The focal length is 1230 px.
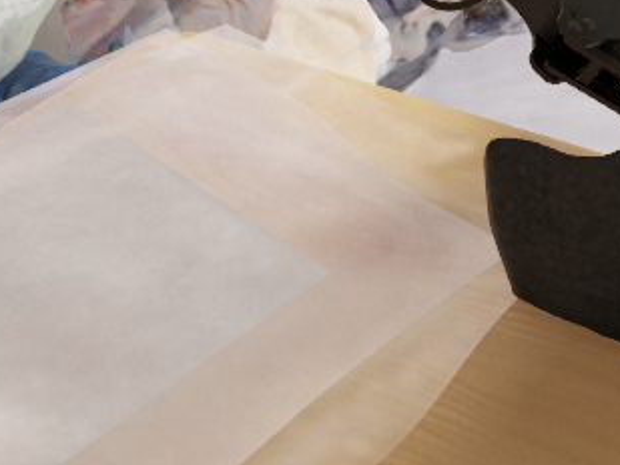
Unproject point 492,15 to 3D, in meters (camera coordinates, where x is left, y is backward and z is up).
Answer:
(-0.320, -2.137, 0.381)

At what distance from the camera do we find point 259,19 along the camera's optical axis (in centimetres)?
179.2

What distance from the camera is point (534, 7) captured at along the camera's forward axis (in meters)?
0.51

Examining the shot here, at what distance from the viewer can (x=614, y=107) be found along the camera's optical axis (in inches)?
19.68

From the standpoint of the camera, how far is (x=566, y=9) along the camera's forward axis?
493 millimetres

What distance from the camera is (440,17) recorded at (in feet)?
6.64

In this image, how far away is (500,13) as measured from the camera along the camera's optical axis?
2.15 m

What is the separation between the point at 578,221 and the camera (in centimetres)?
55.9

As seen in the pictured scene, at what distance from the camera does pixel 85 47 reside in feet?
5.86

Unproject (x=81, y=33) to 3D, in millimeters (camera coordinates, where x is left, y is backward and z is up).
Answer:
(318, -1785, 280)

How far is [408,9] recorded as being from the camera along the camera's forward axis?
2028mm

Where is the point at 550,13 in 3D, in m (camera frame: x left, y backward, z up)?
(-0.100, -0.505, 0.092)
